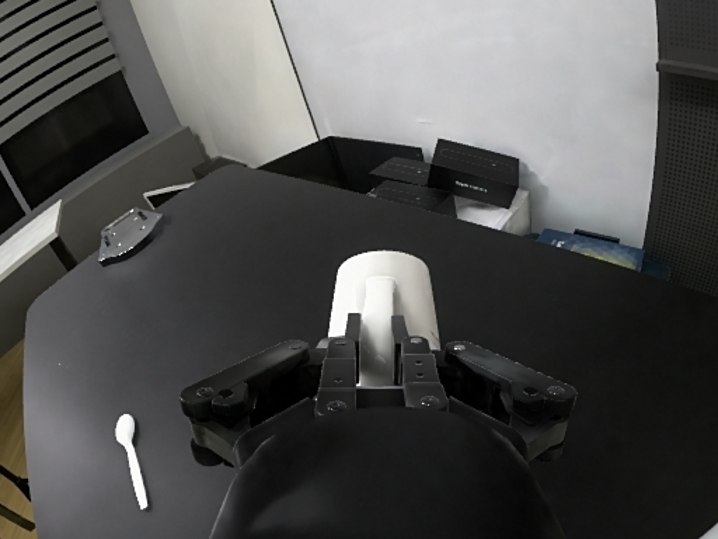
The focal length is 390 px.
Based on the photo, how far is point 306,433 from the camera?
0.228 ft

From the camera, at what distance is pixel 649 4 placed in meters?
0.42

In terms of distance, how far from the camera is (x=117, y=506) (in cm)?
31.1

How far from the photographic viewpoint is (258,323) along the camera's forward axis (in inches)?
18.95

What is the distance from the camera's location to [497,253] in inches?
17.88

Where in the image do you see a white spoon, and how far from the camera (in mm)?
(128,424), 386 mm

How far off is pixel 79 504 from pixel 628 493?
1.753 ft

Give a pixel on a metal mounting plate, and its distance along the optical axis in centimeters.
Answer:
(121, 235), 83.6 centimeters

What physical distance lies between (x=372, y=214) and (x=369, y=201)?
0.04 m

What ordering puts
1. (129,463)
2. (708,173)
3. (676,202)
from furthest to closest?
1. (676,202)
2. (708,173)
3. (129,463)

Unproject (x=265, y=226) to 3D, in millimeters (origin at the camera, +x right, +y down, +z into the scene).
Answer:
(-164, -74, 676)

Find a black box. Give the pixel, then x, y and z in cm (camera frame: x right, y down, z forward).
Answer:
(467, 170), at (23.6, -21.4, 81.6)

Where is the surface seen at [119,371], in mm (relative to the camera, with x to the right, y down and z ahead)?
(-340, 149, 480)

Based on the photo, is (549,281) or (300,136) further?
(300,136)

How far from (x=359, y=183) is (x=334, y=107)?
0.29 meters

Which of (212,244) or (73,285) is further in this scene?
(73,285)

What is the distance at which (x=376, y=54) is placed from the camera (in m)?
0.98

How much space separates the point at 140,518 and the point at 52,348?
46.4 centimetres

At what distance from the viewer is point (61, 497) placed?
1.066 ft

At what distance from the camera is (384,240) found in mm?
541
